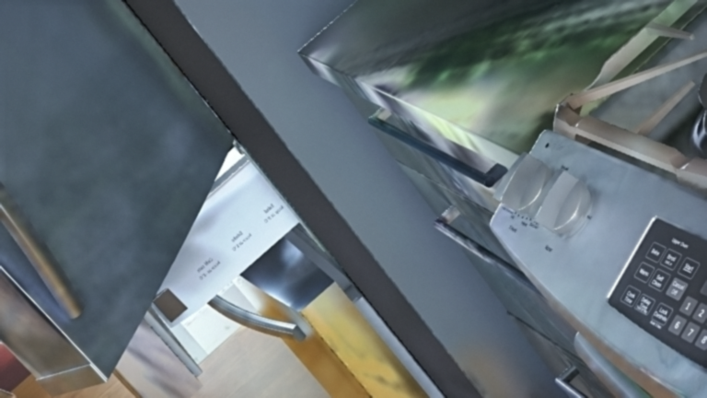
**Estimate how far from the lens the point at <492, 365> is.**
2.45 m

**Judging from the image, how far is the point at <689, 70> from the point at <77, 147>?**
0.75 m

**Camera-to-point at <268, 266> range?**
2.51 m

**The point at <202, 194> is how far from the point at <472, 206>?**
0.35 m

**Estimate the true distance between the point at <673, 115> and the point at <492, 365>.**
0.90 m

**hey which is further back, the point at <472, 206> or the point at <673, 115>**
the point at <472, 206>

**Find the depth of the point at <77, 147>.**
1.97 m

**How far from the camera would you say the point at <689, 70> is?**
1.63 m

